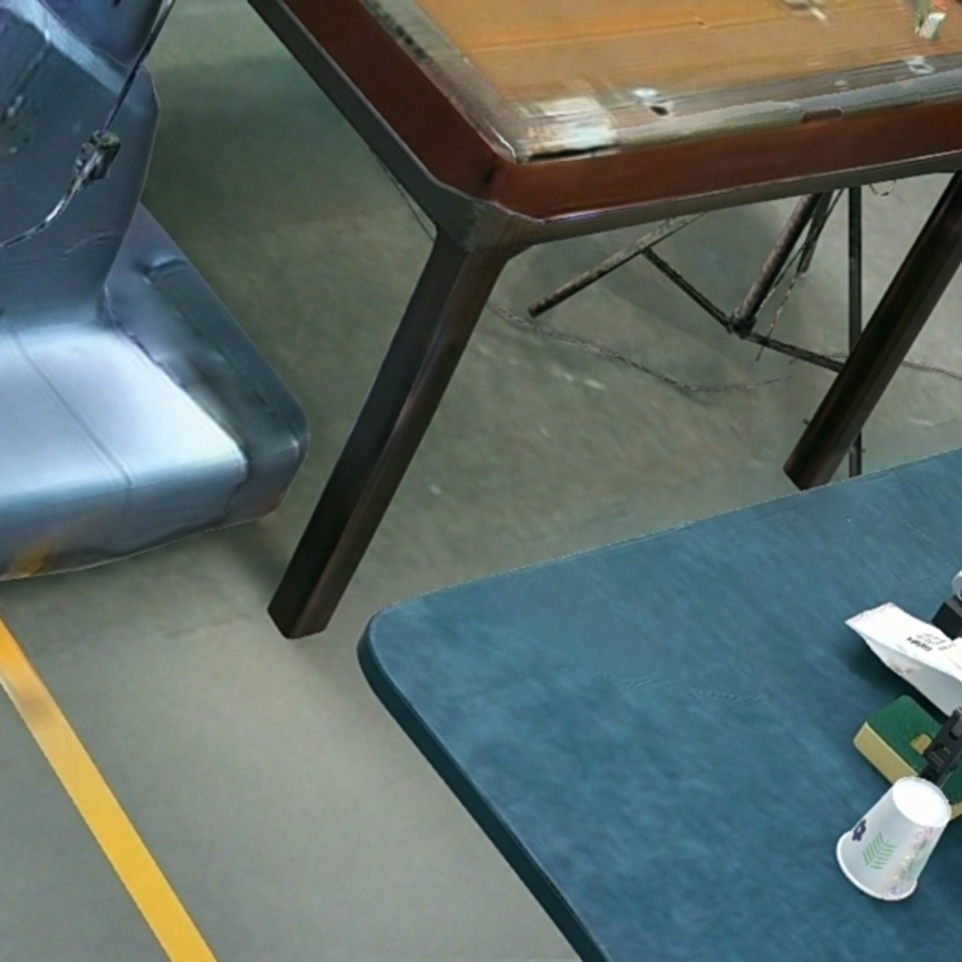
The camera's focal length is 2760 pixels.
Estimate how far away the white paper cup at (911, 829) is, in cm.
229.6
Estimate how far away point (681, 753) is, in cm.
232.9
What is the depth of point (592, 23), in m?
3.17
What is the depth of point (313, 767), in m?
3.20
